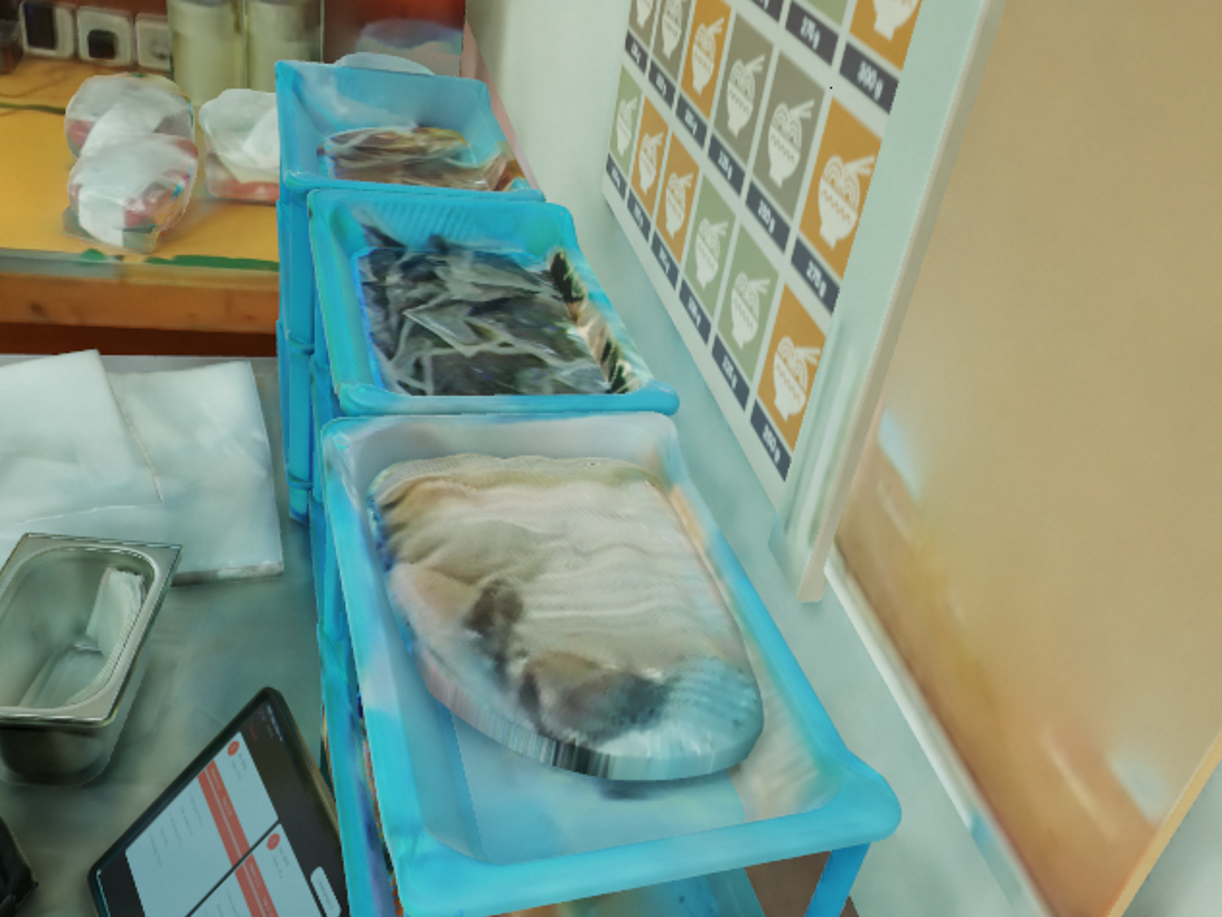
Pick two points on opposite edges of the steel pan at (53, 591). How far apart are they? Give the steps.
Real size ≈ 17.5 cm
Opposite edges: (11, 783), (90, 537)
Size in pixels = √((90 - 11)² + (783 - 537)²) = 258 px
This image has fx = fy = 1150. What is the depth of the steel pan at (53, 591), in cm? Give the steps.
Depth = focal length × real size / size in pixels = 1150 × 17.5 / 258 = 78.0 cm
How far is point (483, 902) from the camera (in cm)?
38.8
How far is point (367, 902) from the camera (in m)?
0.543
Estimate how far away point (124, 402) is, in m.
1.086
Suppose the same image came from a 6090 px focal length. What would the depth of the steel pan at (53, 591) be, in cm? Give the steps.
Depth = focal length × real size / size in pixels = 6090 × 17.5 / 258 = 413.1 cm
